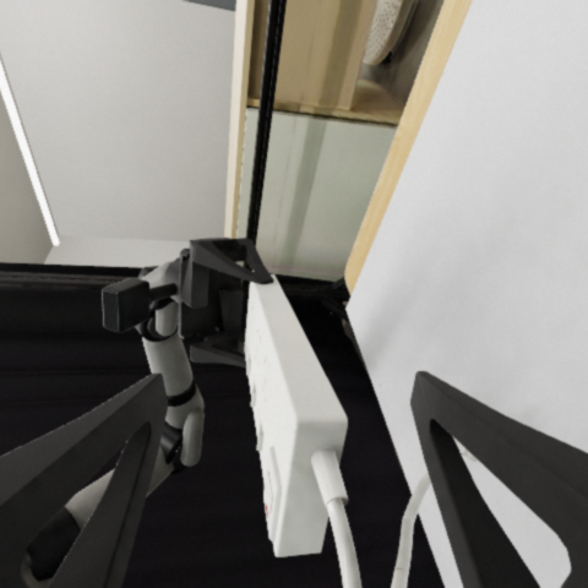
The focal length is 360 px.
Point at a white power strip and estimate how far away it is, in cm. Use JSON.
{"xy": [308, 401], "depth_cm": 16.5}
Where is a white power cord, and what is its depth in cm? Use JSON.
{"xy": [336, 513], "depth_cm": 13.7}
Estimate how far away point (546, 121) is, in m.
0.28
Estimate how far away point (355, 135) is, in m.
1.46
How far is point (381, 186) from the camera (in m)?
0.59
